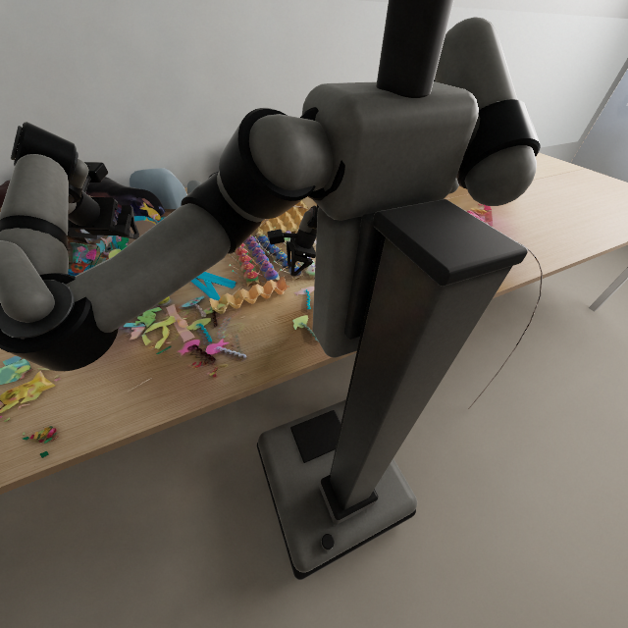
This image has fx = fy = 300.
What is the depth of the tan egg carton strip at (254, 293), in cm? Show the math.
Real span ≈ 24.2 cm
Opposite edges: (212, 307), (286, 284)
Apparent span = √((286 − 212)² + (307 − 284)²) = 77 px
Distance = focal length × real span / apparent span = 300 × 24.2 / 77 = 94.3 cm
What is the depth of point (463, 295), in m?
0.313
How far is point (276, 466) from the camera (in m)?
1.105
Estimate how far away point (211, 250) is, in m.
0.358
